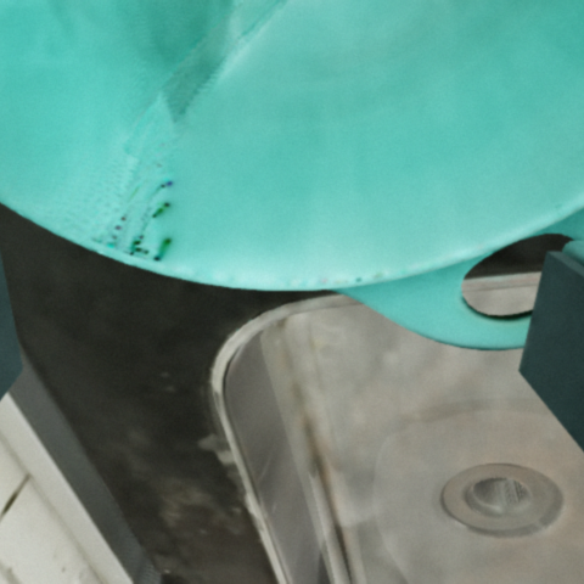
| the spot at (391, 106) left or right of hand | right |
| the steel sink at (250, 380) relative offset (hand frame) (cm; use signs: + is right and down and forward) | -0.9, 15.9, 22.3 |
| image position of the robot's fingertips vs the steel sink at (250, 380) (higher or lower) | higher |
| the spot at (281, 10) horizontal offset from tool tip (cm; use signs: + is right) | 0.5 |
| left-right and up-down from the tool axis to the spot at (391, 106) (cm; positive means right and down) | 3.7, -2.1 |
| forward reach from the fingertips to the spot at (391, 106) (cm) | 9.7 |
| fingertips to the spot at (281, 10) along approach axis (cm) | 13.0 |
